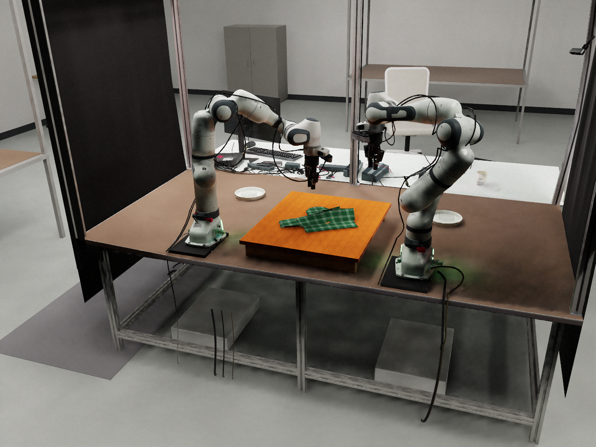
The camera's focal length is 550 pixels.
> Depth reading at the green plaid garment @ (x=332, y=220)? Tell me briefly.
2.78 meters from the camera.
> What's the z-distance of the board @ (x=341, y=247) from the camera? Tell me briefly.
Roughly 2.54 meters.
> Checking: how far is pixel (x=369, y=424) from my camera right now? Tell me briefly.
2.63 meters or so.
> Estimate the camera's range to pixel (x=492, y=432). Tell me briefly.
2.57 meters from the camera.
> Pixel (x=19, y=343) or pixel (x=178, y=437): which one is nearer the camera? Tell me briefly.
Going with pixel (x=178, y=437).
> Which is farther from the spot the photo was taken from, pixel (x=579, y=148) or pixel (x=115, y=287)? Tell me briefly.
Pixel (x=115, y=287), by depth.
